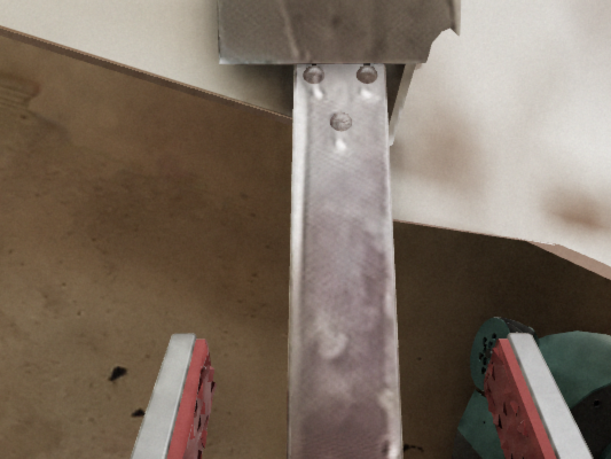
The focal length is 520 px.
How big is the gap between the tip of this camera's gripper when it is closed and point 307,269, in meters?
0.023

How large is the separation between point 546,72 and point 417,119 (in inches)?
1.60

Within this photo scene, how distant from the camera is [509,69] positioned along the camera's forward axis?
140 millimetres

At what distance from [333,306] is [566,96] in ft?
0.310

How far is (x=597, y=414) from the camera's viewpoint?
762mm

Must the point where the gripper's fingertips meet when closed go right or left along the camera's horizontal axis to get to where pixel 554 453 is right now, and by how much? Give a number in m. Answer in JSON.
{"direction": "right", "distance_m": 0.033}

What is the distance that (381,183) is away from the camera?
0.126 m

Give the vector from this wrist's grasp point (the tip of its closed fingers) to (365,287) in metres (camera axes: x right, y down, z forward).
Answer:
(0.004, -0.017, 0.002)

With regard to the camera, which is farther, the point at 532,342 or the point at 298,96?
the point at 298,96

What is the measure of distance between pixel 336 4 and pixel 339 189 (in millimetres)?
50

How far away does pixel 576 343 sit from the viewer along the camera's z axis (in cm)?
91.0

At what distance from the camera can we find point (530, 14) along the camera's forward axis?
143 mm

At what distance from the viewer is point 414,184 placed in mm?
144

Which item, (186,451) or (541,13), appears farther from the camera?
(541,13)

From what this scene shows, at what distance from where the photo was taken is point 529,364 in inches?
4.07

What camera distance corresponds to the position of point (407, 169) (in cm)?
14.3

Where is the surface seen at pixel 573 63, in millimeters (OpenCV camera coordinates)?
(78, -48, 148)

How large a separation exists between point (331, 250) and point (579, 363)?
87.1 cm

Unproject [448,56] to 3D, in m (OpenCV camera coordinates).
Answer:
(0.038, -0.046, 0.136)

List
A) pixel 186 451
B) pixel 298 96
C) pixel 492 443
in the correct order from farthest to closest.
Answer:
pixel 492 443 > pixel 298 96 > pixel 186 451

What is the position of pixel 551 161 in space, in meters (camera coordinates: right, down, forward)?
(0.070, -0.019, 0.145)

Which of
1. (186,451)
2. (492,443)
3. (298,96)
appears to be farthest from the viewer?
(492,443)

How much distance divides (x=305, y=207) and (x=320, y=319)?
0.089 feet

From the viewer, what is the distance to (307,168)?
127 mm

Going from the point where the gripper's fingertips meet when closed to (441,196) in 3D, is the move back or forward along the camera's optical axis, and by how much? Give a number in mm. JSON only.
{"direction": "forward", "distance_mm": 28}

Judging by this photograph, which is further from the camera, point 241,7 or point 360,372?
point 241,7
